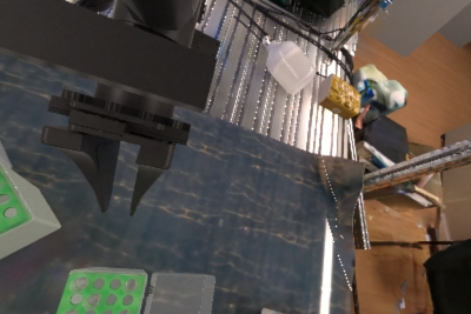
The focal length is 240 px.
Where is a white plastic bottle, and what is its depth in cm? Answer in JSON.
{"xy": [290, 66], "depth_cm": 61.2}
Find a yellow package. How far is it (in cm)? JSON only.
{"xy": [349, 104], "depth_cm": 70.5}
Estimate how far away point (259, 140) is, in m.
0.605
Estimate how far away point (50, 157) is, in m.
0.420
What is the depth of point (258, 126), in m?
0.619
